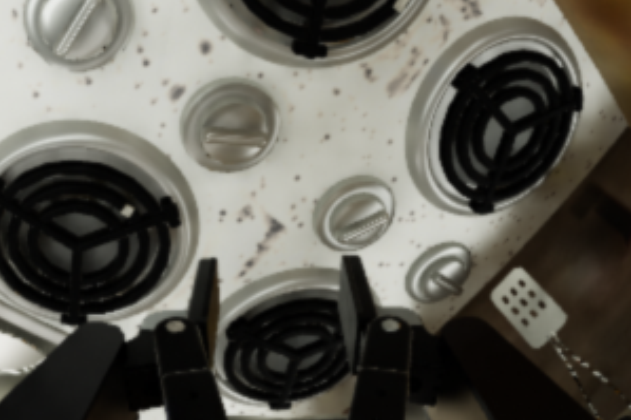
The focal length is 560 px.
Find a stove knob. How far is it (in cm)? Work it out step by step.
Pixel: (243, 110)
Edges: (194, 161), (266, 88)
Size in the image = √((266 - 194)² + (161 - 88)²) = 103 px
True size ≈ 5.2 cm
Distance = focal length × true size / size in the image = 560 × 5.2 / 103 = 28.3 cm
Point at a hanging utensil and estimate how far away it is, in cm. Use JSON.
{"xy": [556, 319], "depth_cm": 27.3}
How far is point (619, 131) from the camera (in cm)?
35.7
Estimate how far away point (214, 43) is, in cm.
26.3
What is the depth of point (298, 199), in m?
0.313
